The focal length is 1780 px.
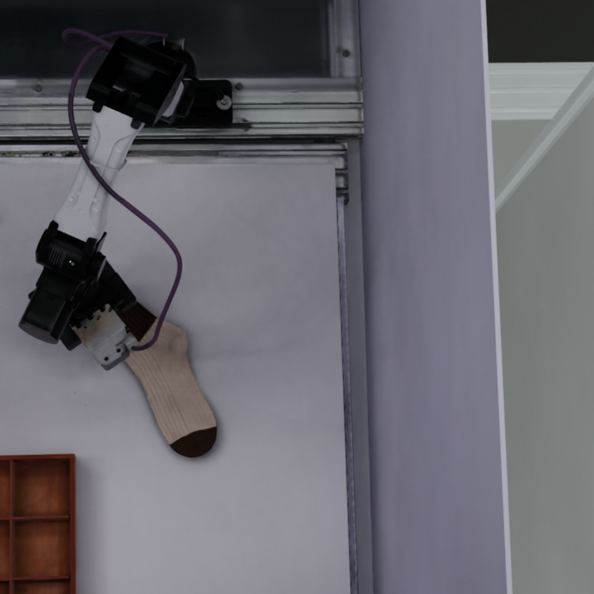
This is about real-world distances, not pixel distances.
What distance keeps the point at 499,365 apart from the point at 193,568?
38.26 inches

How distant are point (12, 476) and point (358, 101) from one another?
0.758 meters

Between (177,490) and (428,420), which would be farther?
(177,490)

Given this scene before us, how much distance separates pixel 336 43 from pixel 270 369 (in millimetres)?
507

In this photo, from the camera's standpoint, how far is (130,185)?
2.630 metres

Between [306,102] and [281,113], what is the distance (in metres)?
0.042

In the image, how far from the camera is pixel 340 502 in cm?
257.0

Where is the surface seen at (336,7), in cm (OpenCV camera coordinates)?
(5.9, -43.9, 270.5)

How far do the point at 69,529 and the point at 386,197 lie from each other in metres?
0.648

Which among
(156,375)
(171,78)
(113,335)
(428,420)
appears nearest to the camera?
(428,420)

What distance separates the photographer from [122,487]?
8.359ft

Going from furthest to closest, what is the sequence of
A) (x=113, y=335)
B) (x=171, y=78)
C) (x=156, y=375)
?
(x=156, y=375), (x=113, y=335), (x=171, y=78)

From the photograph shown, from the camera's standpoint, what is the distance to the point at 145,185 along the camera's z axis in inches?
103.60

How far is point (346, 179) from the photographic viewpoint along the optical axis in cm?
267.7

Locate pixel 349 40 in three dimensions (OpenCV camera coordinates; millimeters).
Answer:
(79, -388, 2697)

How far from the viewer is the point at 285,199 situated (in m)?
2.645

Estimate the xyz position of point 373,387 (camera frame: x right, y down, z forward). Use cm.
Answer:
(11.1, 13.1, 259.1)

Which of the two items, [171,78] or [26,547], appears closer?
[171,78]

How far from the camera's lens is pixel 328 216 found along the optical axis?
2.646 metres

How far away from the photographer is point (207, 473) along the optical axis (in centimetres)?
256.2

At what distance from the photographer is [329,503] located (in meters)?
2.568

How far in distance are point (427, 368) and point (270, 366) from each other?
537 millimetres
